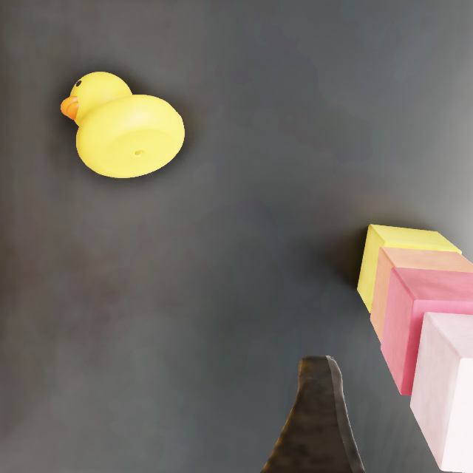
In the tool frame, the yellow rubber duck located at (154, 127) is offset from the fingertips by 85 millimetres to the left, 34 millimetres up and 140 millimetres forward.
In the tool frame, pixel (134, 105) is offset from the fingertips by 93 millimetres to the left, 44 millimetres up and 137 millimetres forward.
In the tool frame, pixel (43, 122) is offset from the fingertips by 145 millimetres to the left, 32 millimetres up and 174 millimetres forward.
The approach-axis offset between the TCP and the yellow cube block located at (376, 234) is 149 millimetres.
According to the wrist camera, pixel (411, 11) sits relative to the claw's center line at 81 millimetres up.
The separation between the fingertips and the bright pink cube block located at (401, 357) measures 75 millimetres.
The along-axis distance from the fingertips to pixel (411, 11) works out to 174 millimetres.
